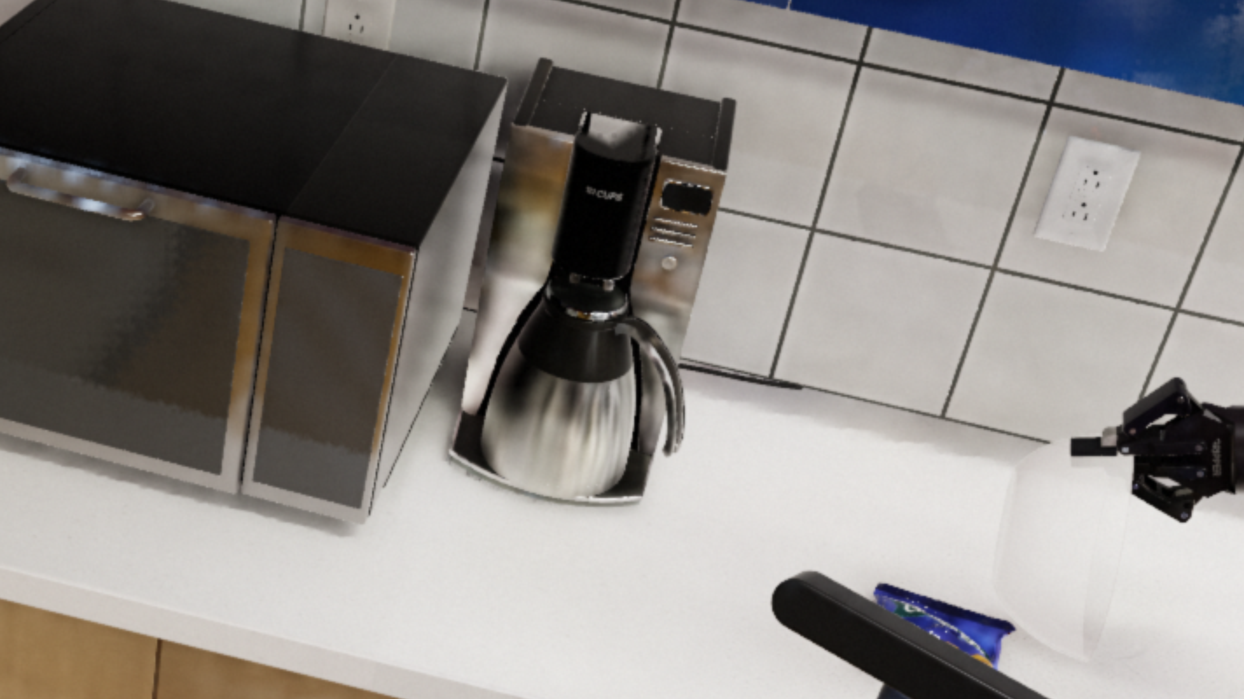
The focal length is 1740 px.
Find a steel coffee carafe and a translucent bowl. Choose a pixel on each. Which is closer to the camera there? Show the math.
Steel coffee carafe: at (556, 451), depth ≈ 172.7 cm
Translucent bowl: at (1075, 549), depth ≈ 143.9 cm
Compare the depths: 143.9 < 172.7
Answer: translucent bowl
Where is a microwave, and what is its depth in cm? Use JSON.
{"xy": [30, 215], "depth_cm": 156.1}
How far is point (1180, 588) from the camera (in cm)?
180.9
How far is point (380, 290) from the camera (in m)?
1.523
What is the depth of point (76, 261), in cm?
157.3
